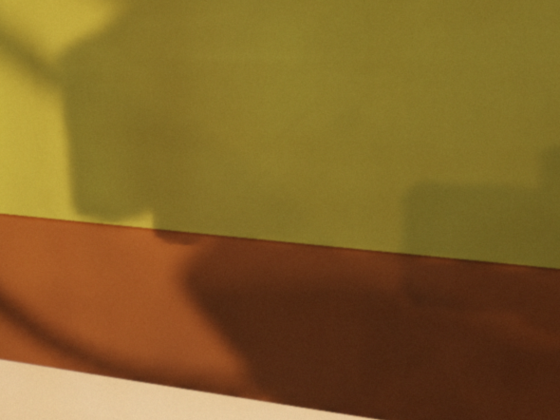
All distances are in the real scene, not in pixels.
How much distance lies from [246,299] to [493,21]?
6.8 centimetres

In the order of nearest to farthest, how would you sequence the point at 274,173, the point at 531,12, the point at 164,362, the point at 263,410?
the point at 531,12 → the point at 274,173 → the point at 164,362 → the point at 263,410

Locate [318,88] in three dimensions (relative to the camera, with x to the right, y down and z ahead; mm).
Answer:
(6, -20, 123)

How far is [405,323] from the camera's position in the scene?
0.442 ft

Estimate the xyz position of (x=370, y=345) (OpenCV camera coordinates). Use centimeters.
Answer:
(1.7, 2.5, 13.8)

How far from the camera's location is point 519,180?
0.392ft

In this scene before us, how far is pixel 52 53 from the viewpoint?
13.4cm

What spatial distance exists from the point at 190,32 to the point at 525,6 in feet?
0.180

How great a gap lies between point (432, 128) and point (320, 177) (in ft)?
0.070

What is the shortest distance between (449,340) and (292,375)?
3.2 cm

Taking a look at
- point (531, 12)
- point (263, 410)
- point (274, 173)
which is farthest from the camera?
point (263, 410)

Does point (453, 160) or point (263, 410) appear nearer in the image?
point (453, 160)

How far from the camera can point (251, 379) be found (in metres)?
0.149

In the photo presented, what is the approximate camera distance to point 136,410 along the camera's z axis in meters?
0.212

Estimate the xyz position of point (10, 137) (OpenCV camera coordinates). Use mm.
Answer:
(-53, -14, 144)

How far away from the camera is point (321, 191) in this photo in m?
0.130

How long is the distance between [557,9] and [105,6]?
0.075 meters

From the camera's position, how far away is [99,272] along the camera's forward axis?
15.0 centimetres

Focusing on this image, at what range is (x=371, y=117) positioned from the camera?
122 millimetres

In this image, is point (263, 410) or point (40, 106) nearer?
point (40, 106)

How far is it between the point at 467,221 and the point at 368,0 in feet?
0.133

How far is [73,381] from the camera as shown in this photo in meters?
0.215

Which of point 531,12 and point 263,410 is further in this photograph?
point 263,410
